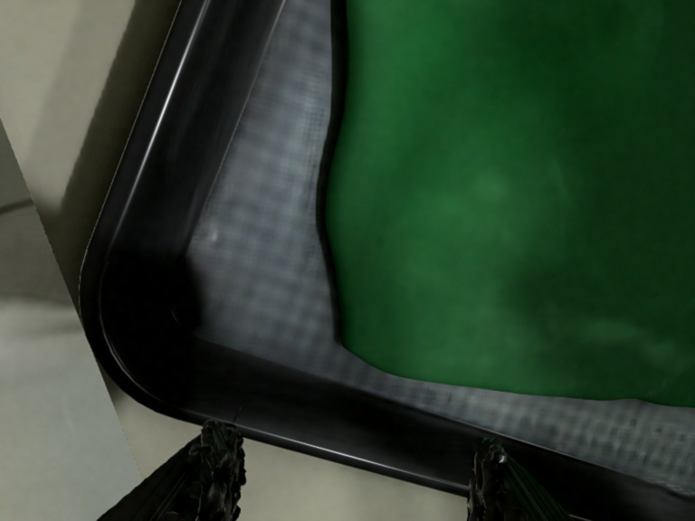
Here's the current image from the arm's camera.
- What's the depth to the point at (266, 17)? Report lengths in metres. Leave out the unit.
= 0.152
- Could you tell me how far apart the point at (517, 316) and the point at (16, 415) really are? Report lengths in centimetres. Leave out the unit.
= 48.2
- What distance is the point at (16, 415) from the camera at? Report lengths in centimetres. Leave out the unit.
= 52.9
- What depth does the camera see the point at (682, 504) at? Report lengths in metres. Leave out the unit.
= 0.217
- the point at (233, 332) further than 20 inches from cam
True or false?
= False.
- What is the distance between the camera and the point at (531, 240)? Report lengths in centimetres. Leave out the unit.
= 17.6
